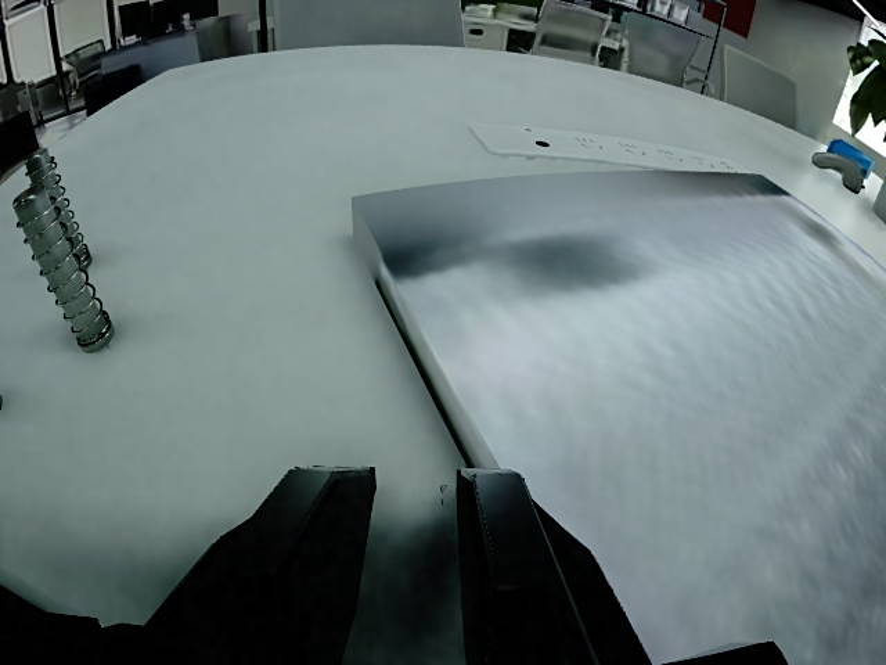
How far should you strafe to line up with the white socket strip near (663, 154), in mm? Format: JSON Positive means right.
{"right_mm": 191}
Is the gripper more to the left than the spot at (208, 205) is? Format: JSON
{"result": false}
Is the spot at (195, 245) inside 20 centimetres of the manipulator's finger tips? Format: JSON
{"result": true}
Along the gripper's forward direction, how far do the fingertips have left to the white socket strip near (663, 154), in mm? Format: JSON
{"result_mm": 229}
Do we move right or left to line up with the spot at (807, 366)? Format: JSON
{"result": "right"}
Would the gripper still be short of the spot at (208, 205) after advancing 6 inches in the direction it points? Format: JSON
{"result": false}
